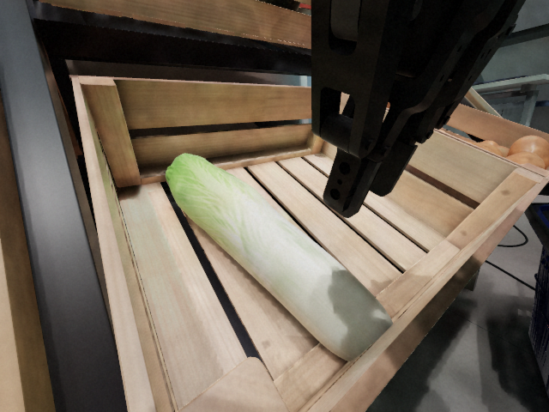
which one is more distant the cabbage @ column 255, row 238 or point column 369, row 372 the cabbage @ column 255, row 238
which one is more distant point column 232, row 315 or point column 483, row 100 point column 483, row 100
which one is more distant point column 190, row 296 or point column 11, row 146 point column 190, row 296
